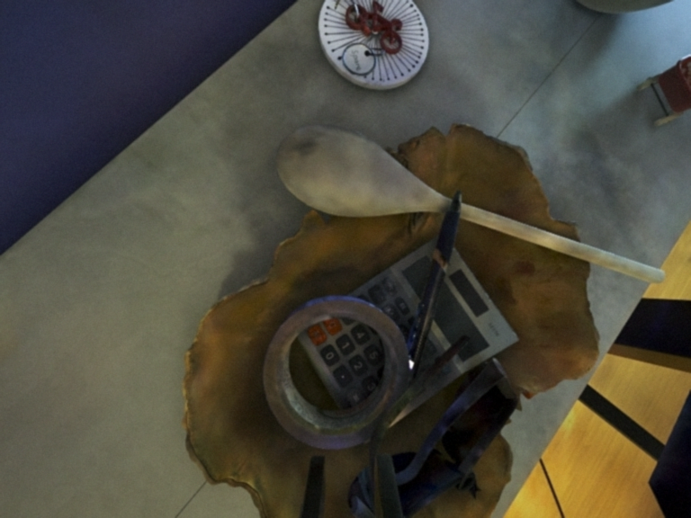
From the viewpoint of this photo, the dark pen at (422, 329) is 19.1 centimeters away.
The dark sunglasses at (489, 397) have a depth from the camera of 19.2 centimeters.
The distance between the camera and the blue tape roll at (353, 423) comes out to 18.1 centimeters.
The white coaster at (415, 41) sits 25.7 centimeters from the camera.
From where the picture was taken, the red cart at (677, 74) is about 25.9 centimeters away.
